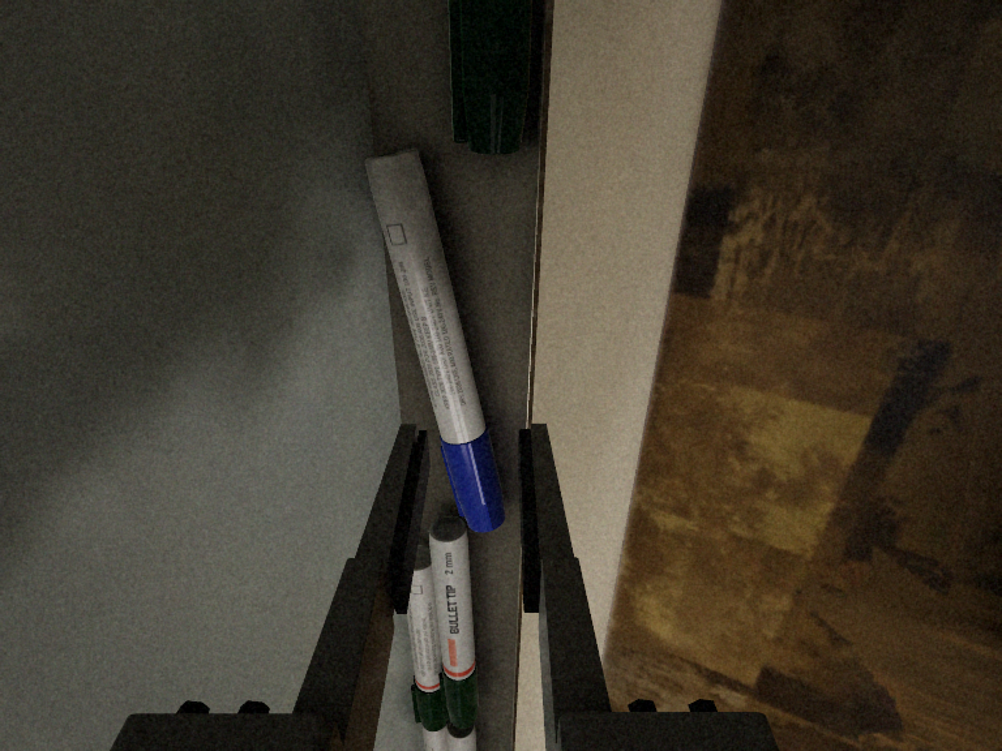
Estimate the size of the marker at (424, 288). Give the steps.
Actual span ≈ 9.5 cm
Opposite edges: (390, 152), (463, 443)
Span in the image = sqrt((463 - 390)^2 + (443 - 152)^2) = 300 px
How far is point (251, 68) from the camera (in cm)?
13.1
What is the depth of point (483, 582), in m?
0.262
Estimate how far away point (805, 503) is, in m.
1.087
